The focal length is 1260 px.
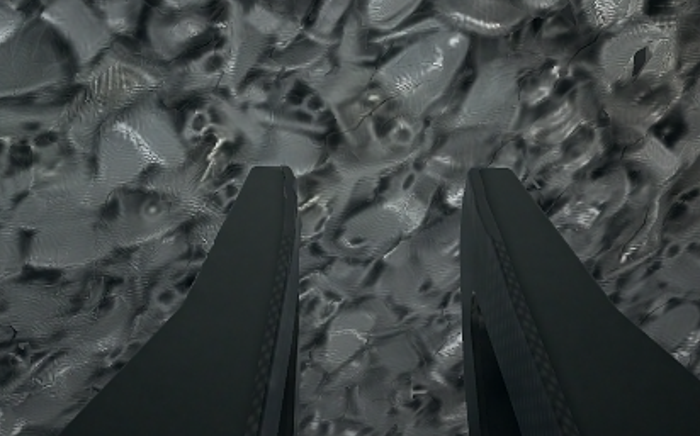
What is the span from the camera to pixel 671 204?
45.3cm

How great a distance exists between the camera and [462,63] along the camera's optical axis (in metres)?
0.37

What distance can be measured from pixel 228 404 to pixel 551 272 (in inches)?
1.41

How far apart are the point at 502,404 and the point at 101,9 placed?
234 mm

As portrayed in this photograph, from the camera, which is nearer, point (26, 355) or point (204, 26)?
point (204, 26)

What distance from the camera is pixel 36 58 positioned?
349 mm

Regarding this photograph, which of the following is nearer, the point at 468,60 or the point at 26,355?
the point at 468,60

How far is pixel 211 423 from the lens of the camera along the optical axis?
0.09 m

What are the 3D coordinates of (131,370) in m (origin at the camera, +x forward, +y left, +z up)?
(0.099, 0.017, -0.012)

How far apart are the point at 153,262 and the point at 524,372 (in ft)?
1.08

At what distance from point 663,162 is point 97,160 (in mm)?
183

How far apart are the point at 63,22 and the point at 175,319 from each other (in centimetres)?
25.1

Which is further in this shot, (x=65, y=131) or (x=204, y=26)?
(x=65, y=131)

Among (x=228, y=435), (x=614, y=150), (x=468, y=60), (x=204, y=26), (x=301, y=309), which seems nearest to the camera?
(x=228, y=435)

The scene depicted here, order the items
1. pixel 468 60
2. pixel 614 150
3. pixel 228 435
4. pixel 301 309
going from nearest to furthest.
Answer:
pixel 228 435
pixel 468 60
pixel 614 150
pixel 301 309

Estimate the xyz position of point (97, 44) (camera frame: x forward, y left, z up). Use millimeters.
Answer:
(344, 70, 48)

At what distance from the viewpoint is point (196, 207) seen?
0.40 meters

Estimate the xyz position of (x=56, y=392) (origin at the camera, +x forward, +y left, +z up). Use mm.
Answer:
(505, 118, -70)

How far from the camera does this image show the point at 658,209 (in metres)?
0.43

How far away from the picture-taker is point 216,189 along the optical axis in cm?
39.4

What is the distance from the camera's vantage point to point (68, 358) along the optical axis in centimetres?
48.9

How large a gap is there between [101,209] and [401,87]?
0.345 ft

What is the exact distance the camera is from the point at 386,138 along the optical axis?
0.38m
